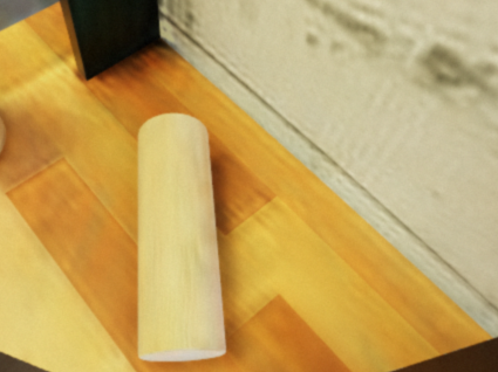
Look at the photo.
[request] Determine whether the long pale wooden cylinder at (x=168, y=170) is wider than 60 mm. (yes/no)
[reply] No.
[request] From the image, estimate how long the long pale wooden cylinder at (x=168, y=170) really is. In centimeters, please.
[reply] 9.0 cm.
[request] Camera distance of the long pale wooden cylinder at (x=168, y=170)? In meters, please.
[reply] 0.144 m.
